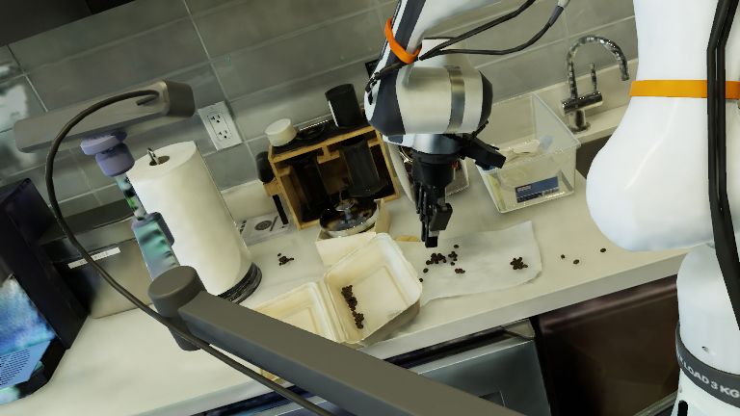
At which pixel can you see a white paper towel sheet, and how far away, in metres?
(482, 270), 1.084 metres

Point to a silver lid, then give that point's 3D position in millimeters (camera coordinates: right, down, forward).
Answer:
[347, 214], at (-47, 13, 1247)

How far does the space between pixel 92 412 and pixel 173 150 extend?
50.2 centimetres

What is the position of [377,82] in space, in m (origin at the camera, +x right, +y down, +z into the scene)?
(0.010, -0.172, 0.819)

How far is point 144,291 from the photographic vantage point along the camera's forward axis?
51.84 inches

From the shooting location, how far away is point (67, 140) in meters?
0.506

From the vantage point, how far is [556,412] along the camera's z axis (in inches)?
65.58

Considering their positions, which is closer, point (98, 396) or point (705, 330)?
point (705, 330)

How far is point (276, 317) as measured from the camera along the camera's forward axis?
1147 mm

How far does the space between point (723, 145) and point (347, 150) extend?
0.971 metres

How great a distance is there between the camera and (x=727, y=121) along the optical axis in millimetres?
460

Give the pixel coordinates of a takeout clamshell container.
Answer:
[392,278]

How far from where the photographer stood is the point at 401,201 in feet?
4.580

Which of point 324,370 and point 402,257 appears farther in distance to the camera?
point 402,257

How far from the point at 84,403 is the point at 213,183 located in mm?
469

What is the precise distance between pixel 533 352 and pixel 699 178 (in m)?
0.585

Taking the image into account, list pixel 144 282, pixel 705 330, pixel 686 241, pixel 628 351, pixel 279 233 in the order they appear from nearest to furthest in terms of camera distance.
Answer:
pixel 686 241 → pixel 705 330 → pixel 628 351 → pixel 144 282 → pixel 279 233

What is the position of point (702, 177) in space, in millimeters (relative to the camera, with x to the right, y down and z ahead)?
(258, -24, 465)

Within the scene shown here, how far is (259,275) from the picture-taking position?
1.286 m

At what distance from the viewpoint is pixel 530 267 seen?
1048 millimetres
